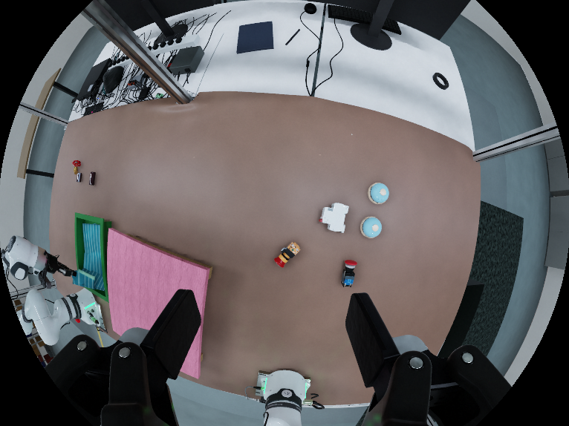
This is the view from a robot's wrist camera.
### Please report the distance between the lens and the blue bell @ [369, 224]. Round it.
Depth: 53 cm.

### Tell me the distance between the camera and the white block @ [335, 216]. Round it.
Roughly 53 cm.

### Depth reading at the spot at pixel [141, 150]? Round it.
About 61 cm from the camera.

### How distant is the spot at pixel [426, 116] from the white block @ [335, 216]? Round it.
It's about 56 cm.

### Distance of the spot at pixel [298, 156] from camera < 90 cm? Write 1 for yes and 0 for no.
1

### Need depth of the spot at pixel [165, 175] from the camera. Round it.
Maybe 60 cm.

